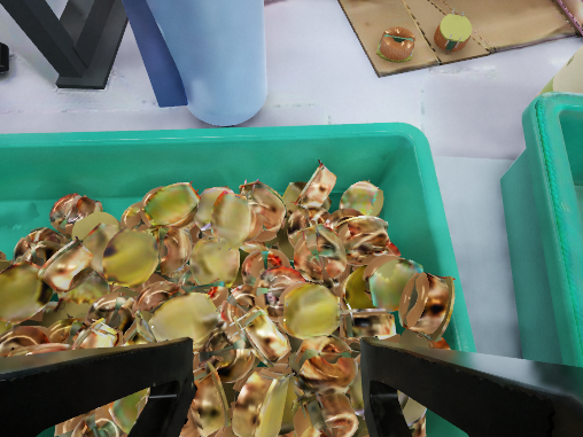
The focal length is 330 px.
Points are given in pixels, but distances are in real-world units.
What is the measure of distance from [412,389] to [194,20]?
8.11 inches

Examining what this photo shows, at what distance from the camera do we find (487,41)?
1.035 ft

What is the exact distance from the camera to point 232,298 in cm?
18.8

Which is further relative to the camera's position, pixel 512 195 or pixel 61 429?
pixel 512 195

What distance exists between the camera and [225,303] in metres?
0.187

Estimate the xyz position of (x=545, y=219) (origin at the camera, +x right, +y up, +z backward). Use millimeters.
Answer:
(136, -1, -176)

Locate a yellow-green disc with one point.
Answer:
(15, 287)

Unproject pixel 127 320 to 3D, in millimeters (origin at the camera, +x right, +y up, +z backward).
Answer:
(-91, -57, -186)

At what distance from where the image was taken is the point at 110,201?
253 mm

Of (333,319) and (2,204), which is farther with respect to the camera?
(2,204)

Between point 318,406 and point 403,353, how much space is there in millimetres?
112

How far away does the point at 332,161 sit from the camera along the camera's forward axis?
23.0 centimetres

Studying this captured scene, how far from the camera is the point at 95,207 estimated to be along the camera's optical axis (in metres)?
0.241

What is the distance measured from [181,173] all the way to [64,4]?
269mm

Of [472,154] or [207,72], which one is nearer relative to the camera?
[207,72]

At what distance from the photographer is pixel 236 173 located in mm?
236

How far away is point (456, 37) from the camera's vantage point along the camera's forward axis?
0.296 meters

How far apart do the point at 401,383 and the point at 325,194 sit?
0.157 m
